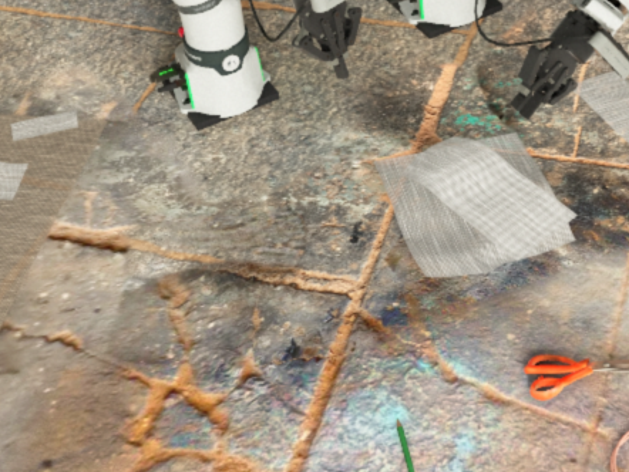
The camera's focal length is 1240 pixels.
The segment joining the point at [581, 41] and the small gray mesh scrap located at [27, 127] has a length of 1.03 m.
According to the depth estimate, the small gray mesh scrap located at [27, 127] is 2.34 m from the camera.
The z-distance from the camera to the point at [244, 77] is 2.27 m.
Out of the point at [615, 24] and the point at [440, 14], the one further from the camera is the point at [440, 14].
